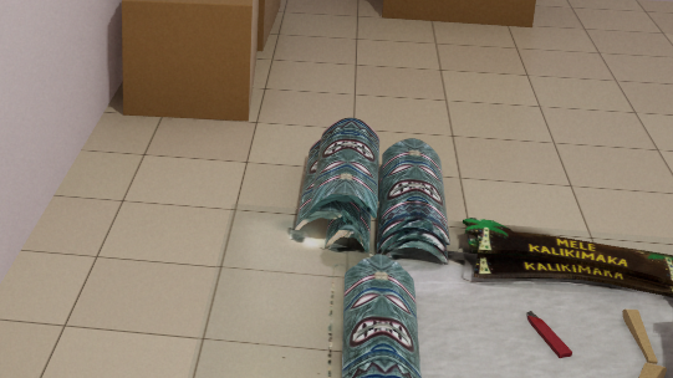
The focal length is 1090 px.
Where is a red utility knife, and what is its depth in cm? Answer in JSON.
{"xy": [552, 337], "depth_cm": 231.6}
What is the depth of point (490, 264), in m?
2.566
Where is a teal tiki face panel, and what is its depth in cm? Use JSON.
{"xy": [416, 178], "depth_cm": 280.8}
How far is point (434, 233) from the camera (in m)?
2.623
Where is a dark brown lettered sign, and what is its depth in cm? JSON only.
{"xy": [638, 260], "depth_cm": 256.1}
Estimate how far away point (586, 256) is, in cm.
256.7
